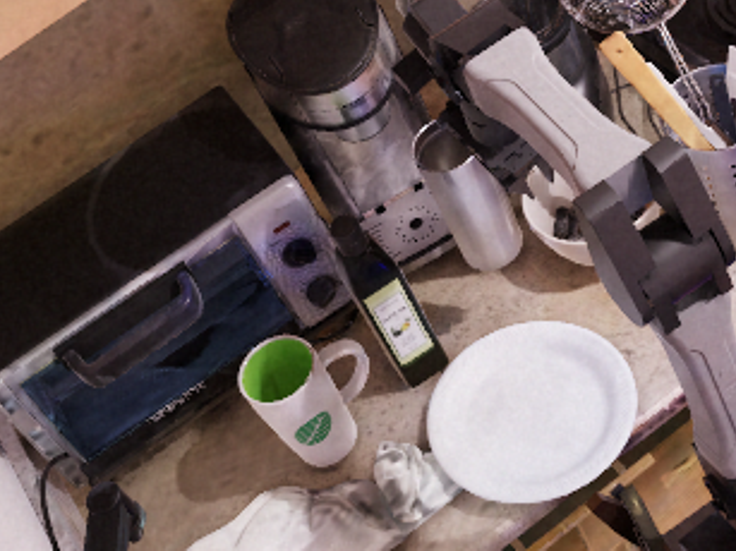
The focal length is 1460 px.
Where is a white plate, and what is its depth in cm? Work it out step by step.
Pixel: (531, 444)
Edge pixels: (427, 412), (634, 412)
Apparent size = 634 - 427 = 207 px
Real size ≈ 21.9 cm
Distance = focal length · real size / apparent size = 1460 · 21.9 / 207 = 154.5 cm
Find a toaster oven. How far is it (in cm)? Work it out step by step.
Pixel: (233, 231)
Edge pixels: (72, 182), (220, 402)
Apparent size = √((220 - 72)² + (402 - 182)²) = 265 px
Real size ≈ 30.0 cm
Distance = focal length · real size / apparent size = 1460 · 30.0 / 265 = 165.3 cm
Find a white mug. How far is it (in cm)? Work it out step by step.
Pixel: (276, 365)
Edge pixels: (237, 385), (345, 405)
Apparent size = √((345 - 237)² + (405 - 385)²) = 110 px
Real size ≈ 11.8 cm
Distance = focal length · real size / apparent size = 1460 · 11.8 / 110 = 156.6 cm
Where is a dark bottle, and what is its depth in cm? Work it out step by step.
Pixel: (387, 305)
Edge pixels: (366, 323), (414, 294)
Apparent size = √((414 - 366)² + (323 - 294)²) = 56 px
Real size ≈ 5.7 cm
Distance = focal length · real size / apparent size = 1460 · 5.7 / 56 = 148.6 cm
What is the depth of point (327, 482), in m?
1.555
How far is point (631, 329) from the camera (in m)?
1.559
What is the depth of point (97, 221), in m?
1.603
